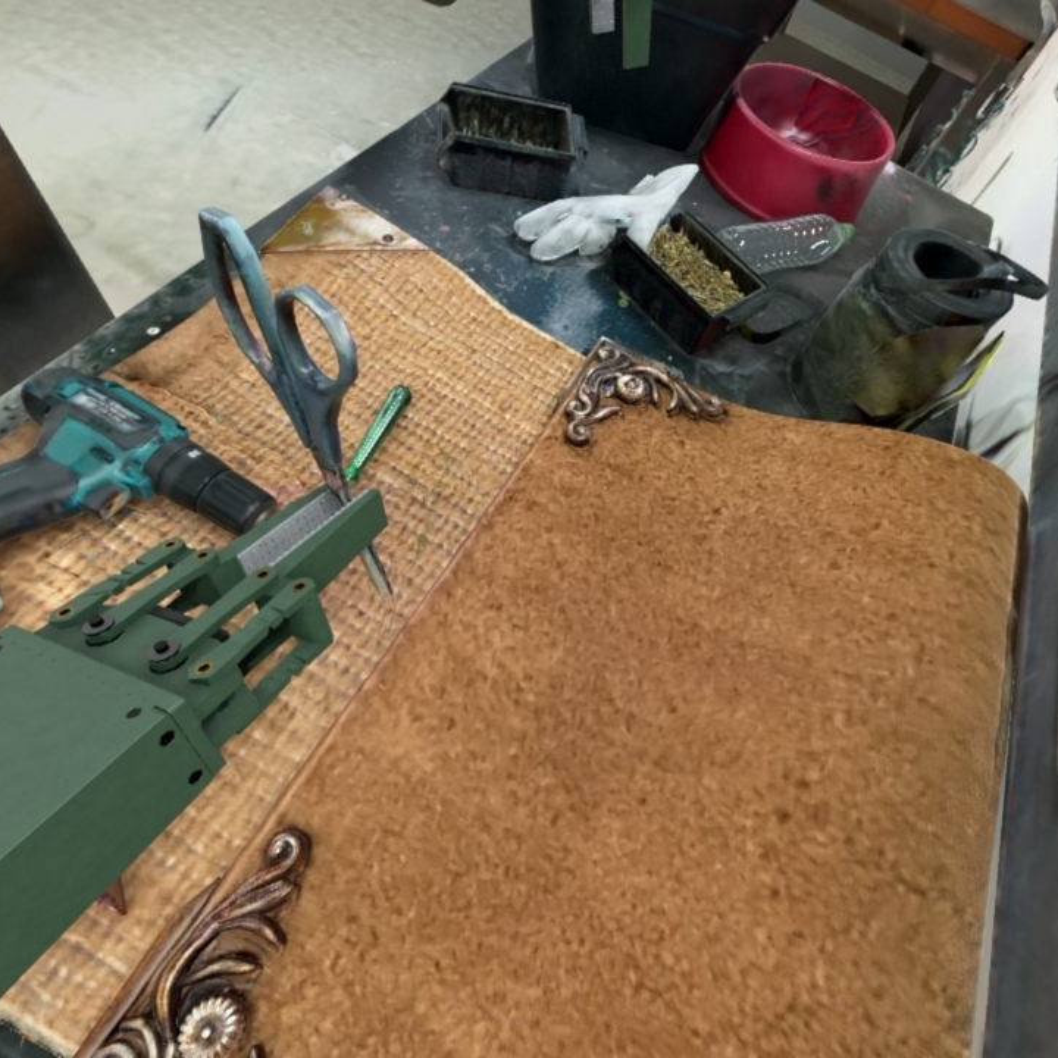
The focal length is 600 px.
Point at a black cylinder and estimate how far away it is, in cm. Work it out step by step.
Pixel: (891, 316)
Edges: (848, 286), (974, 384)
Apparent size = √((974 − 848)² + (384 − 286)²) = 160 px
True size ≈ 16.0 cm
Distance from the camera = focal length × true size / apparent size = 600 × 16.0 / 160 = 60.0 cm
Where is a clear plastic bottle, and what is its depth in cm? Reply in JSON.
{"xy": [778, 237], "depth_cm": 76.6}
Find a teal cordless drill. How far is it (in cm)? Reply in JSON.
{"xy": [83, 432], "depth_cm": 42.4}
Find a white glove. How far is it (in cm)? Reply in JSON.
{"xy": [551, 224], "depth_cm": 72.1}
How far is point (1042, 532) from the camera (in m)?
0.537
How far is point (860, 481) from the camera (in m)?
0.510
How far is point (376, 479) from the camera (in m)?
0.521
